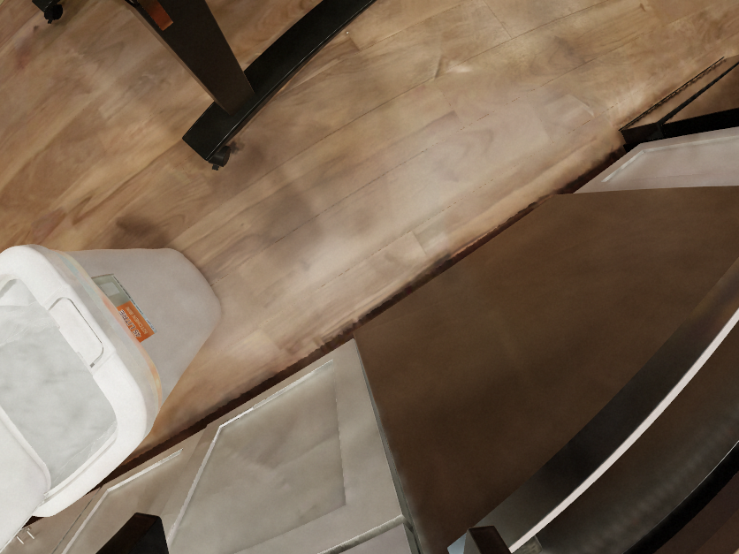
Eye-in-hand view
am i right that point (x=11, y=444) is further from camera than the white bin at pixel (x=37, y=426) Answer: no
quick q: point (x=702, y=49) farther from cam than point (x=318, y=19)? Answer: yes
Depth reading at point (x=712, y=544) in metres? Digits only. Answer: 0.135
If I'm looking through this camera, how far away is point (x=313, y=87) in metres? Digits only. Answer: 0.927
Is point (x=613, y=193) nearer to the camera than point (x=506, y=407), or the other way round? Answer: point (x=506, y=407)
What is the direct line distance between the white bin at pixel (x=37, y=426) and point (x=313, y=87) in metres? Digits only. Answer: 0.943
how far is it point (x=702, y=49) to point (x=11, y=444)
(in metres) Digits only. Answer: 2.215
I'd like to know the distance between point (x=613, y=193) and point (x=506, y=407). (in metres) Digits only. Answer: 0.554
